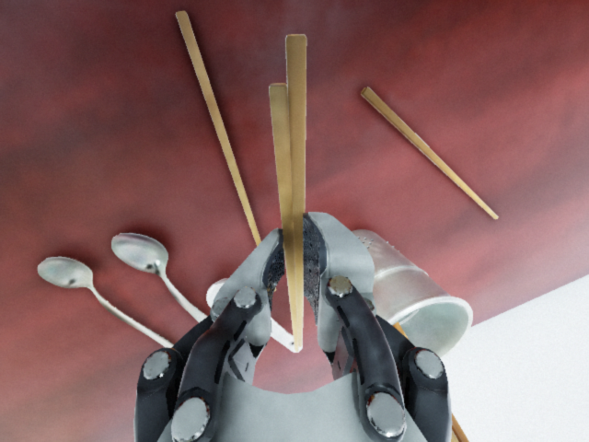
Q1. Point <441, 323> vs point <358, 264>: is the first one nearer the camera? Return a boolean.
A1. false

Q2. From the camera, how far is point <373, 319>, in millimeters?
A2. 66 millimeters

Q3. Quick sanity check: the metal spoon at <140, 252> more than 100 millimeters out from the camera? Return a boolean.
A3. true

Q4. whether point <282, 209> is farther from the viewer than point <223, 430>
Return a boolean.
A4. true

Q5. dist point <282, 209> to the metal spoon at <140, 252>, in millimeters?
A5. 166 millimeters

Q6. Range to point <247, 362>, in millimeters?
A6. 79 millimeters

Q7. Estimate depth: point <248, 331>. I need it in millimeters.
A7. 87 millimeters

